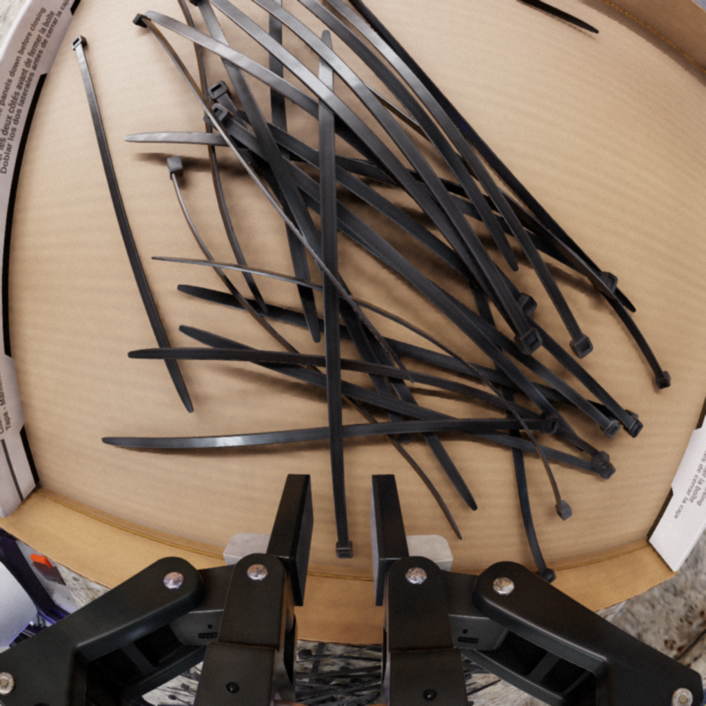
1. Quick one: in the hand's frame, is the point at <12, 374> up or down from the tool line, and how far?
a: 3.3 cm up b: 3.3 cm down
a: 3.3 cm up
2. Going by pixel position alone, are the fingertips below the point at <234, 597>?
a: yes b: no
b: no
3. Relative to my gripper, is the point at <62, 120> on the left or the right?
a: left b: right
a: left
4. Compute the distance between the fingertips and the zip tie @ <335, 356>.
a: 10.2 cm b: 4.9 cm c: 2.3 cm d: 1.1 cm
b: 4.9 cm
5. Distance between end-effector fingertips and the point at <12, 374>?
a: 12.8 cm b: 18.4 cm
b: 18.4 cm
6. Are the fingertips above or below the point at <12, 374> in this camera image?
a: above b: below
b: below
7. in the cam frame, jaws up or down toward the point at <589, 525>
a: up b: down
b: down
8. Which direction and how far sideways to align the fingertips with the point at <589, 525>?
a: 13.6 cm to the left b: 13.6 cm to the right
b: 13.6 cm to the right
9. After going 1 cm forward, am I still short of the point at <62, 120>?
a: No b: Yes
b: Yes
